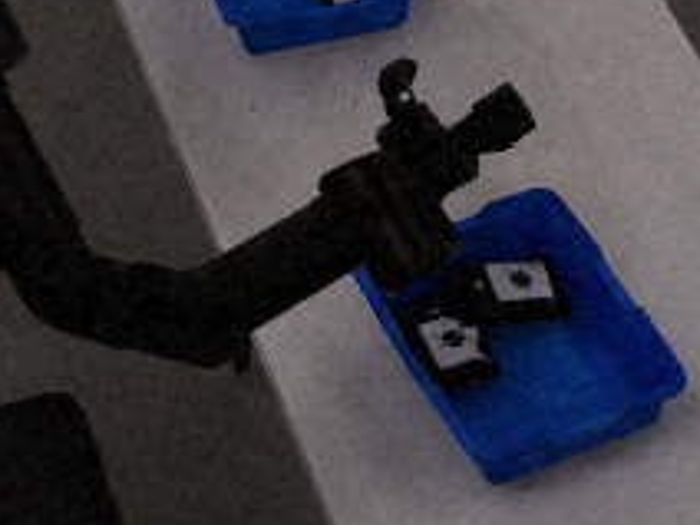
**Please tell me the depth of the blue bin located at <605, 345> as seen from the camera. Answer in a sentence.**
From the viewpoint of this photo, the blue bin located at <605, 345> is 2.82 m away.

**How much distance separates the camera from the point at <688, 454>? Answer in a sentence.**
The distance between the lens and the point at <688, 454> is 2.72 m.

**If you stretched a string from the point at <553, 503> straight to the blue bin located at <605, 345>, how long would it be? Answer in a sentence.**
In the real scene, the point at <553, 503> and the blue bin located at <605, 345> are separated by 0.21 m, point to point.

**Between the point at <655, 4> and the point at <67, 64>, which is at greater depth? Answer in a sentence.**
Seen from the camera, of the point at <655, 4> and the point at <67, 64> the further one is the point at <67, 64>.

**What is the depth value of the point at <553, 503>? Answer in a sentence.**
The estimated depth of the point at <553, 503> from the camera is 2.69 m.

